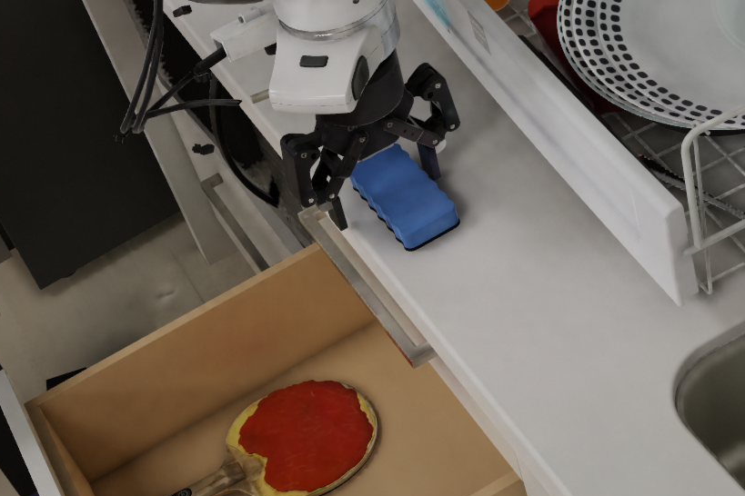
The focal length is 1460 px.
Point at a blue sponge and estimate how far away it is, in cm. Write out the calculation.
Pixel: (414, 207)
Edges: (378, 218), (428, 176)
Span in the image = sqrt((428 - 378)^2 + (218 - 176)^2) = 65 px
True span ≈ 5.5 cm
Depth = focal length * true span / span in the image = 1460 * 5.5 / 65 = 123.5 cm
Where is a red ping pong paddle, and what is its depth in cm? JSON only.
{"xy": [330, 443], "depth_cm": 156.0}
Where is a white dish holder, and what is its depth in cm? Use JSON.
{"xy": [525, 88], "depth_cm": 114.2}
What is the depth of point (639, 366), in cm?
106.4
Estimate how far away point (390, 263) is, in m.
1.20
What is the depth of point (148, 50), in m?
0.99
